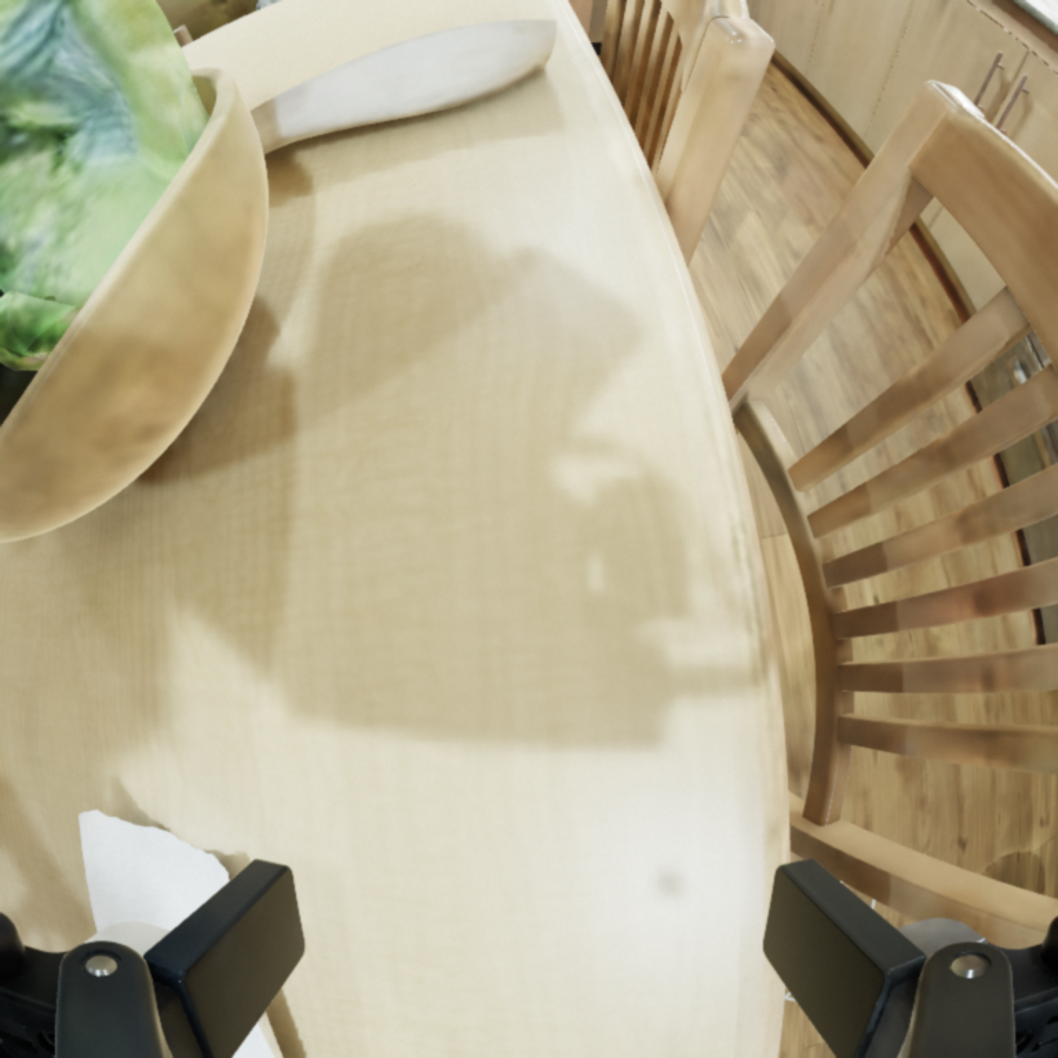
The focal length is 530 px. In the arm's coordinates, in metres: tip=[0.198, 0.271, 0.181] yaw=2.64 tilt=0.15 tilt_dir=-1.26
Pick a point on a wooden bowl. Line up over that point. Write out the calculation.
Wooden bowl: pixel (87, 396)
Where the gripper would land: (561, 779)
Error right in the image ≈ -0.149 m
Error up in the image ≈ 0.122 m
Image right, in the arm's axes = (cos(yaw), sin(yaw)) = (cos(2.64), sin(2.64)) = (-0.877, 0.481)
Image up, in the arm's axes = (-sin(yaw), cos(yaw)) = (-0.481, -0.877)
Move = error right · image right + error up · image up = -0.149 · (-0.877, 0.481) + 0.122 · (-0.481, -0.877) = (0.072, -0.179) m
Goal = tip + move = (0.198, 0.271) + (0.072, -0.179) = (0.270, 0.092) m
Length of the move = √(0.072² + (-0.179)²) = 0.193 m
Lined up before moving (within 0.02 m)? 0.193 ≥ 0.02, so no
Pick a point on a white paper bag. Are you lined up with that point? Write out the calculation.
White paper bag: pixel (349, 102)
Where the gripper would land: (561, 779)
Error right in the image ≈ -0.132 m
Error up in the image ≈ 0.394 m
Image right, in the arm's axes = (cos(yaw), sin(yaw)) = (cos(2.64), sin(2.64)) = (-0.877, 0.481)
Image up, in the arm's axes = (-sin(yaw), cos(yaw)) = (-0.481, -0.877)
Move = error right · image right + error up · image up = -0.132 · (-0.877, 0.481) + 0.394 · (-0.481, -0.877) = (-0.074, -0.409) m
Goal = tip + move = (0.198, 0.271) + (-0.074, -0.409) = (0.124, -0.138) m
Length of the move = √((-0.074)² + (-0.409)²) = 0.416 m
Lined up (within 0.02 m)? 0.416 ≥ 0.02, so no
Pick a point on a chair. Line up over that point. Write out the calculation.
Chair: pixel (963, 171)
Where the gripper would land: (561, 779)
Error right in the image ≈ 0.215 m
Error up in the image ≈ 0.261 m
Image right, in the arm's axes = (cos(yaw), sin(yaw)) = (cos(2.64), sin(2.64)) = (-0.877, 0.481)
Image up, in the arm's axes = (-sin(yaw), cos(yaw)) = (-0.481, -0.877)
Move = error right · image right + error up · image up = 0.215 · (-0.877, 0.481) + 0.261 · (-0.481, -0.877) = (-0.314, -0.125) m
Goal = tip + move = (0.198, 0.271) + (-0.314, -0.125) = (-0.116, 0.146) m
Length of the move = √((-0.314)² + (-0.125)²) = 0.338 m
Lined up before moving (within 0.02 m)? 0.338 ≥ 0.02, so no
